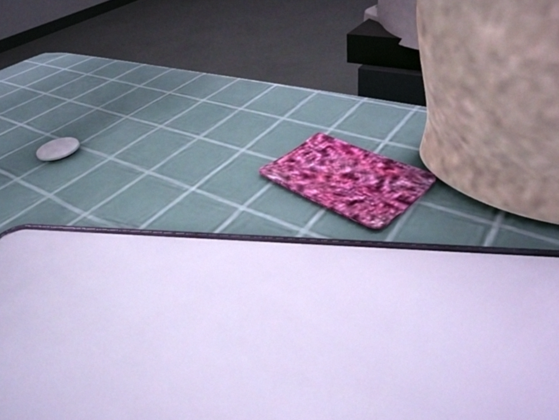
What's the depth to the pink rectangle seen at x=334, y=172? ~0.254 meters
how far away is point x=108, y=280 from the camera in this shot ~0.196 meters
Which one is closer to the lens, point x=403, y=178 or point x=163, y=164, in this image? Point x=403, y=178
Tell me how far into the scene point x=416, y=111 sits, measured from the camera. ~0.304 meters
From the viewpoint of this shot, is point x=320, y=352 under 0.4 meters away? Yes
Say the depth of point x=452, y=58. ~0.177 meters
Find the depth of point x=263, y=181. ~0.257 meters
